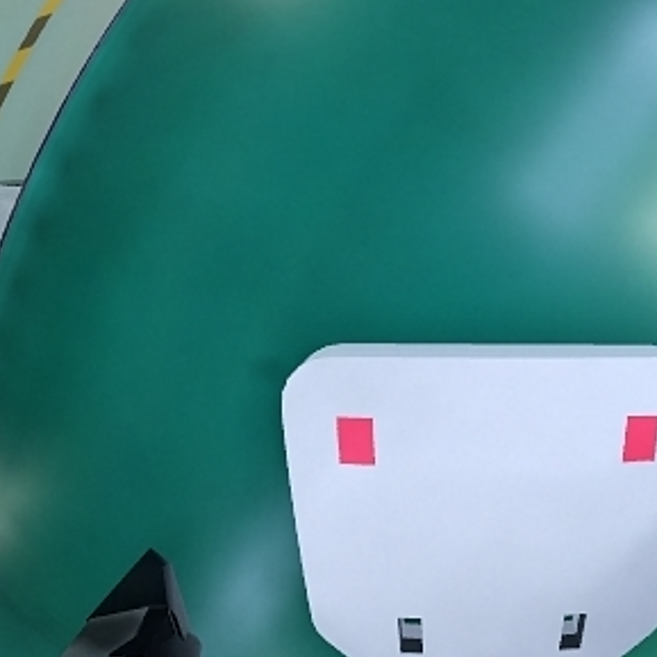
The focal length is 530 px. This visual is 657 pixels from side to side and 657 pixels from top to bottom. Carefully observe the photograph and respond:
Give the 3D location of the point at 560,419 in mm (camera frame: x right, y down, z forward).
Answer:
(36, 14, 77)

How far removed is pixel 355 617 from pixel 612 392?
64mm

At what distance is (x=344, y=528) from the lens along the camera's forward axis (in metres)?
0.089

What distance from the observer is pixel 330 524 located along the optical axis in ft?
0.292

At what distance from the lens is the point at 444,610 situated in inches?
3.46

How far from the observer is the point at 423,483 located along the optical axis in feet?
0.274

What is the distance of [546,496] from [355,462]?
3.2 centimetres

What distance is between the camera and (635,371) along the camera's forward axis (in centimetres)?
7.2

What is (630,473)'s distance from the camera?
0.247ft

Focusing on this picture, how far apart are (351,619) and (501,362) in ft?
0.191

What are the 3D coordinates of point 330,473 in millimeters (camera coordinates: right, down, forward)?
(0, 24, 87)

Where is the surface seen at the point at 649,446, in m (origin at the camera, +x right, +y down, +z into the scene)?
(0.051, 0.020, 0.074)

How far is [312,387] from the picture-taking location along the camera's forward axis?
0.085 metres

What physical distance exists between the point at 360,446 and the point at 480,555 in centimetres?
2.9

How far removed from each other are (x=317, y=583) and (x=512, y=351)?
5.6 cm

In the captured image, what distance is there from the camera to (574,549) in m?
0.080

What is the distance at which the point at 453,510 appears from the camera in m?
0.083
